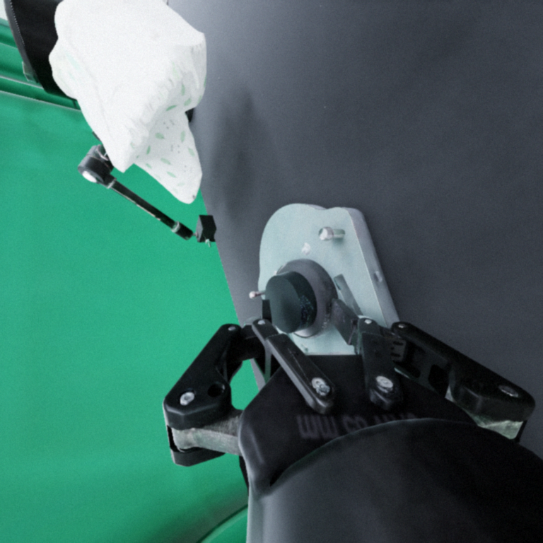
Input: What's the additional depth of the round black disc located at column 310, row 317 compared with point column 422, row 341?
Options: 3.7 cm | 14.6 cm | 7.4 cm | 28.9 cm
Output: 7.4 cm
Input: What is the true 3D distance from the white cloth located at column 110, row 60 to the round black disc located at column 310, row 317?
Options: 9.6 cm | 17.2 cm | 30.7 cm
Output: 30.7 cm
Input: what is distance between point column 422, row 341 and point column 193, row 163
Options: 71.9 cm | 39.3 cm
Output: 39.3 cm
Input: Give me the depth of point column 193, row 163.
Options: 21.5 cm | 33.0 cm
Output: 33.0 cm
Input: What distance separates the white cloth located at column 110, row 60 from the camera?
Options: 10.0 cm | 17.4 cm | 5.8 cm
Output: 17.4 cm
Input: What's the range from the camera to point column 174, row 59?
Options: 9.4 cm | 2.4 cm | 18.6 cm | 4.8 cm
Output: 18.6 cm
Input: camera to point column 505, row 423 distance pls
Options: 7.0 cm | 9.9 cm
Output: 7.0 cm
